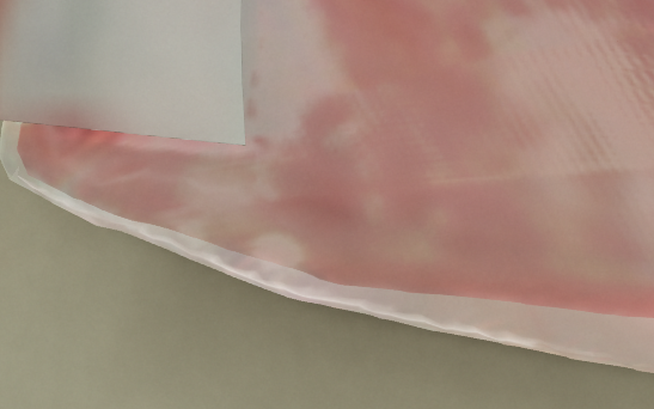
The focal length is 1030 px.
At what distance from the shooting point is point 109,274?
0.262m

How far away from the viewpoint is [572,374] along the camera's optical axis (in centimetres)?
27.8

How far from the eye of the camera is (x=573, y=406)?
0.896ft

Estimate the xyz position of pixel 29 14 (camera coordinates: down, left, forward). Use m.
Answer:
(-0.039, 0.061, 0.217)

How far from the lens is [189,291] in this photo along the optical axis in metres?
0.265

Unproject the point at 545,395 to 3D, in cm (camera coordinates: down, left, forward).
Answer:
(5.1, -5.9, 27.3)

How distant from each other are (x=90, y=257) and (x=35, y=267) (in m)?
0.013

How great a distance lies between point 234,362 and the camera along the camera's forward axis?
257 mm

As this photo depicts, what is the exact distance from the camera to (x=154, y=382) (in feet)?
0.820

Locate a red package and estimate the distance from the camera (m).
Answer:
(426,120), 0.222 m

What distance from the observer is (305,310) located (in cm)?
27.0

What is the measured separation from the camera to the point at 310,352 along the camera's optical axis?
264 mm
